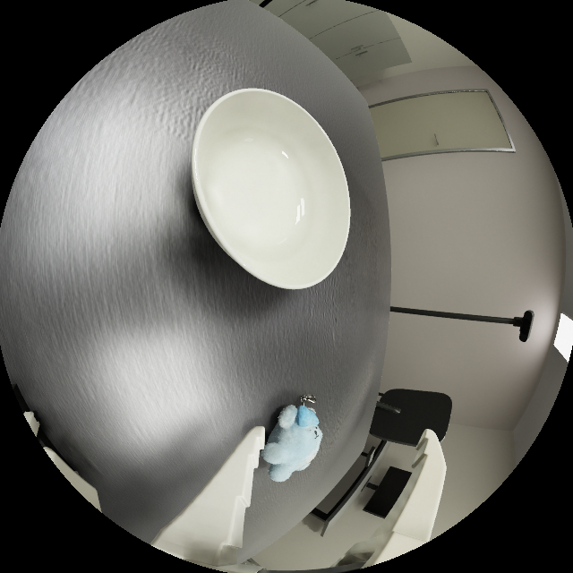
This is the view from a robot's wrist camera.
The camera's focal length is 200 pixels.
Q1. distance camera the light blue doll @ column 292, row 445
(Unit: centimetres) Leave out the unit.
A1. 14.9

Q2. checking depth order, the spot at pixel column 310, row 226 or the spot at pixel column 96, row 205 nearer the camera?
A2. spot at pixel column 96, row 205

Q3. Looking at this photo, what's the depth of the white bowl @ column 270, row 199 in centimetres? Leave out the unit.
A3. 15.3

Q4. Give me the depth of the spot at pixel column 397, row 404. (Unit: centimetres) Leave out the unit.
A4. 110.3

